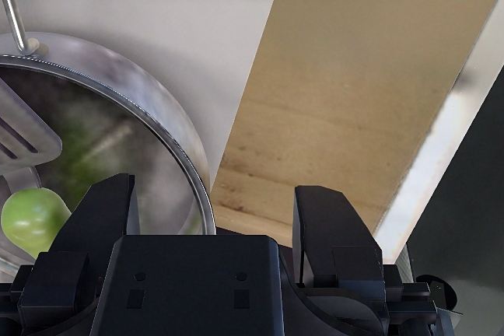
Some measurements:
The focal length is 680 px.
Q1. Are the gripper fingertips closer than 300 millimetres to the point at column 444, row 127?
A1. Yes

Q2. lateral/vertical alignment correction for the point at column 141, row 147
Reply in plain English.
A2. 22 millimetres left and 13 millimetres up, then it's aligned.

Q3. Is the robot's tool lined up with the point at column 480, row 92, allowing 50 millimetres of error?
A3. No

Q4. Question for the scene: gripper goes 200 millimetres ahead in its facing direction — is the point at column 480, row 92 still beyond it?
A4. No

Q5. How far ahead of the fingertips is the point at column 141, row 147, measured along the gripper's pointing direction? Reply in plain English.
A5. It's 12 millimetres.

